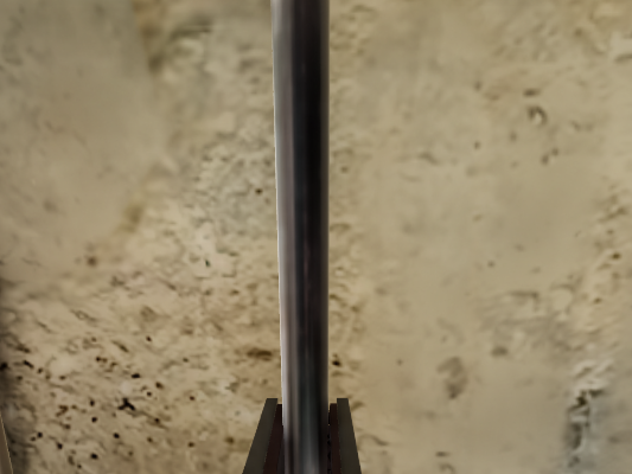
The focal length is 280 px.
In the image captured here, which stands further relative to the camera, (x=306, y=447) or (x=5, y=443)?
(x=5, y=443)

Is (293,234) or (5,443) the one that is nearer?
(293,234)

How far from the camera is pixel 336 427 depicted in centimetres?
7.3

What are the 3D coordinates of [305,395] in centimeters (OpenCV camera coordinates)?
(-0.3, 3.8, 6.7)

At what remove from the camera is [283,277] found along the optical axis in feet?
0.21

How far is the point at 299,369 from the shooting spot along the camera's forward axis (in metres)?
0.07

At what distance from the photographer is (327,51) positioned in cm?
5.7

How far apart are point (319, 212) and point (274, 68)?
0.103 feet

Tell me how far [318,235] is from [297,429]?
0.05 m

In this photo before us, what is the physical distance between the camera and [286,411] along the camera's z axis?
70mm

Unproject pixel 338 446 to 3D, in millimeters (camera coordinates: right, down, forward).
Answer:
(6, 51, 67)

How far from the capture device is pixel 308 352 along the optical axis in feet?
0.21

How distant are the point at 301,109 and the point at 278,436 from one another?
7.8cm

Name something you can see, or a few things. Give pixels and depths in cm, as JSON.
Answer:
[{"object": "silver metal rod", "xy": [304, 120], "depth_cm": 5.6}]

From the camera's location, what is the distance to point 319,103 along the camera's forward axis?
0.06 metres

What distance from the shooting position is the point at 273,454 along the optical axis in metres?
0.07
